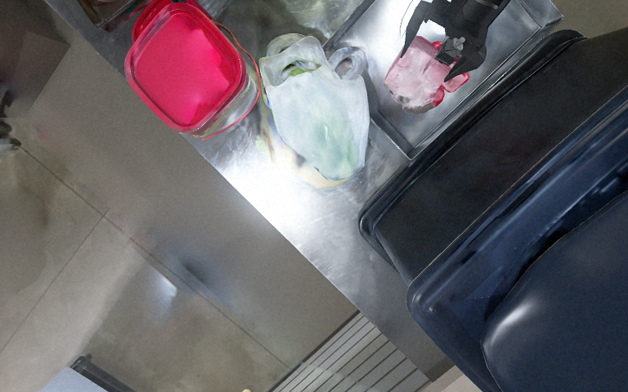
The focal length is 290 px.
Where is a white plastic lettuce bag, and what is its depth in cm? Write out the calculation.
Location: (335, 137)
Opposite edges: (311, 36), (318, 171)
Size in the image = √((318 − 311)² + (171 − 36)²) = 135 px
Real size ≈ 27.9 cm
Depth = focal length × real size / size in the image = 290 × 27.9 / 135 = 59.9 cm
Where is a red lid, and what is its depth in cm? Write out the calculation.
Location: (190, 96)
Opposite edges: (144, 28), (225, 109)
Size in the image = √((225 − 144)² + (109 − 28)²) = 115 px
Real size ≈ 17.9 cm
Depth = focal length × real size / size in the image = 290 × 17.9 / 115 = 45.1 cm
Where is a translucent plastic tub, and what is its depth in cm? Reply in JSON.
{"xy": [244, 98], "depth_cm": 54.9}
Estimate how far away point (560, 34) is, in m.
0.601
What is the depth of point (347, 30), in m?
0.651
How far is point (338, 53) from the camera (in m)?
0.624
